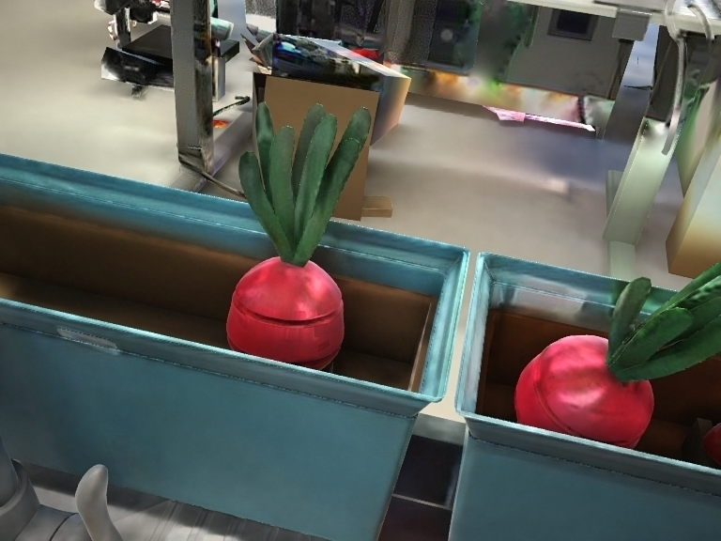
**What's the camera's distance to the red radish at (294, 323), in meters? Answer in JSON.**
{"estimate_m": 0.296}

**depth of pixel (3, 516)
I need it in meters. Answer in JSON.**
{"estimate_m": 0.301}

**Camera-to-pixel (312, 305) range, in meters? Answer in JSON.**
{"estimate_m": 0.298}

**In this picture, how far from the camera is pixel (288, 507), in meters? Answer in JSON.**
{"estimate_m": 0.327}

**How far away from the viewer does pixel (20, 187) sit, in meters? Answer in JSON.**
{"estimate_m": 0.356}

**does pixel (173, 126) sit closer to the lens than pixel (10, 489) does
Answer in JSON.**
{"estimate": false}

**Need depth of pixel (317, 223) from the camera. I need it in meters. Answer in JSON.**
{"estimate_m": 0.297}

